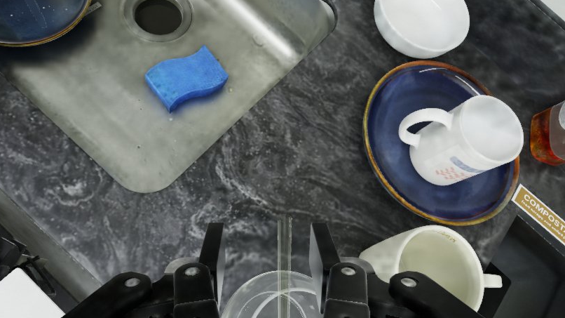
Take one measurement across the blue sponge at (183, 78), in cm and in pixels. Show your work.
Real span ≈ 11.7 cm
Edges: (154, 93), (218, 62)
Span in the image = sqrt((218 - 154)^2 + (93 - 62)^2) = 71 px
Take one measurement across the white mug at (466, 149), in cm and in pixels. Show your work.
Real span ≈ 7.9 cm
Edges: (452, 109), (476, 174)
Span in the image = sqrt((476 - 452)^2 + (174 - 109)^2) = 69 px
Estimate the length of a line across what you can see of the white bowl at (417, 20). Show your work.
Real span ≈ 13.9 cm
Edges: (374, 17), (469, 17)
Span in the image = 469 - 374 = 95 px
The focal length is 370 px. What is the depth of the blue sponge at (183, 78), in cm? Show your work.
Depth = focal length * real span / span in the image = 370 * 11.7 / 71 = 61.0 cm
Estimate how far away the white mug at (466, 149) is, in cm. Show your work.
Depth = focal length * real span / span in the image = 370 * 7.9 / 69 = 42.4 cm
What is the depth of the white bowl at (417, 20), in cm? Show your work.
Depth = focal length * real span / span in the image = 370 * 13.9 / 95 = 54.1 cm
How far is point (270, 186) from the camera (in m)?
0.452
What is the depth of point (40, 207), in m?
0.393
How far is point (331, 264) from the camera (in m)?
0.134
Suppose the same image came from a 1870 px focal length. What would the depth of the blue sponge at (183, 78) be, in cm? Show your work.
Depth = focal length * real span / span in the image = 1870 * 11.7 / 71 = 308.2 cm
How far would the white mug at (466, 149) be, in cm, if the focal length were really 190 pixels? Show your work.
Depth = focal length * real span / span in the image = 190 * 7.9 / 69 = 21.8 cm
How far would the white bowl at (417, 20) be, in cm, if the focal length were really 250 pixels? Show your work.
Depth = focal length * real span / span in the image = 250 * 13.9 / 95 = 36.6 cm
